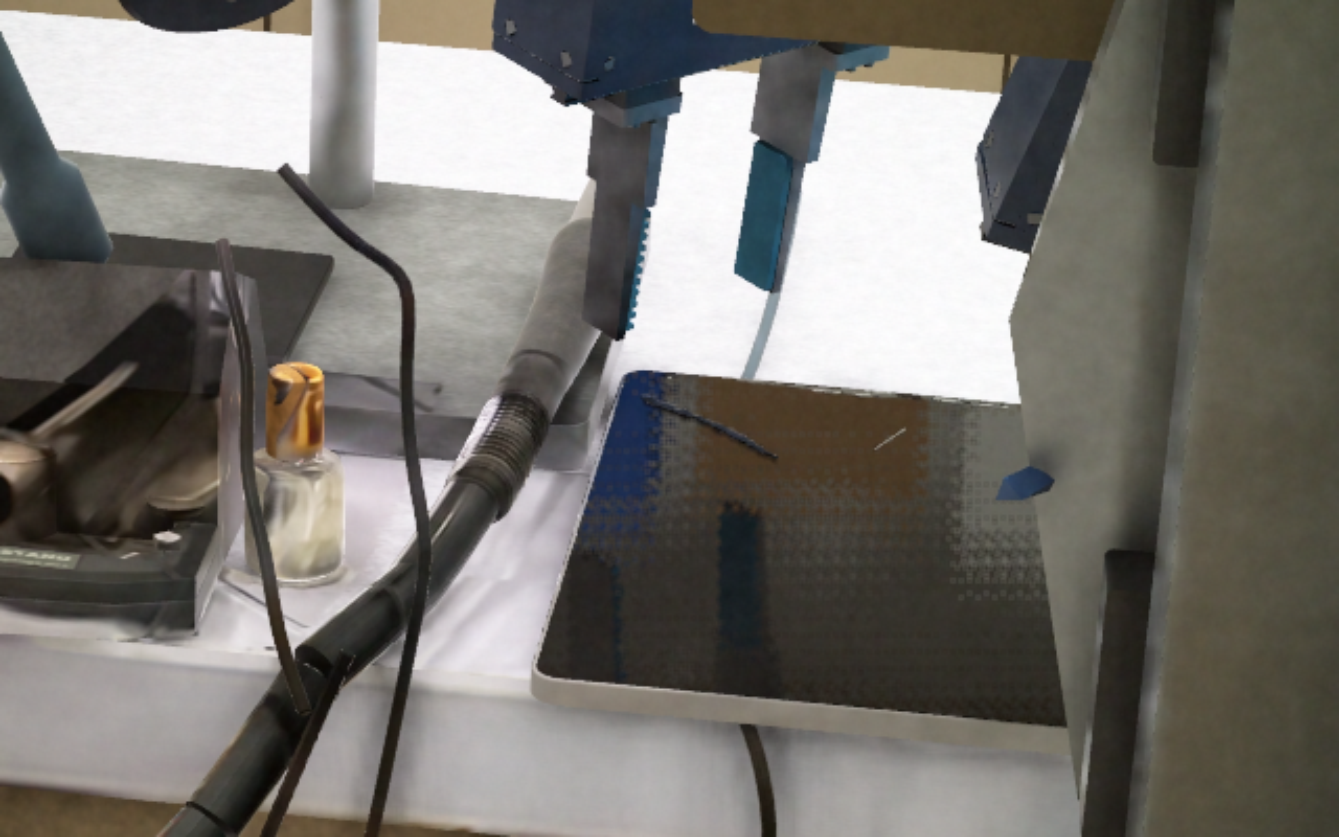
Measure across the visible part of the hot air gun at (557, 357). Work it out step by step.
Real size: about 2.3 cm
Edges: (516, 339), (581, 367)
Apparent size = sqrt((581 - 516)^2 + (367 - 339)^2) = 71 px
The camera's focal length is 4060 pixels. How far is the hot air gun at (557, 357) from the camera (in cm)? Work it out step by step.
Distance = focal length * real size / apparent size = 4060 * 2.3 / 71 = 131.5 cm
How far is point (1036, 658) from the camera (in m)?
1.182
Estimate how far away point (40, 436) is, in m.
1.206
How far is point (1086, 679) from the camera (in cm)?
60.3
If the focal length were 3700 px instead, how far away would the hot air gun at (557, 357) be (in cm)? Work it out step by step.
Distance = focal length * real size / apparent size = 3700 * 2.3 / 71 = 119.9 cm
